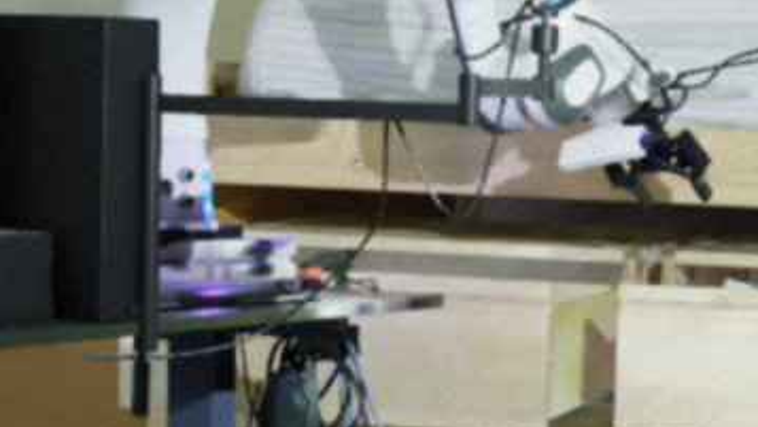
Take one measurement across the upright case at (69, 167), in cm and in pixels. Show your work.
Real size ≈ 31.2 cm
Edge pixels: (67, 320), (72, 15)
Size in pixels = √((72 − 67)² + (320 − 15)²) = 305 px
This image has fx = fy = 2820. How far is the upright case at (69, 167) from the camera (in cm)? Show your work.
Depth = focal length × real size / size in pixels = 2820 × 31.2 / 305 = 288.5 cm
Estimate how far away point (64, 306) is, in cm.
289.7
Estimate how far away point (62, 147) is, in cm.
288.5
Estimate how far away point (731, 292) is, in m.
3.708
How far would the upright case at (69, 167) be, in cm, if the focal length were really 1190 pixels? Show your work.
Depth = focal length × real size / size in pixels = 1190 × 31.2 / 305 = 121.7 cm
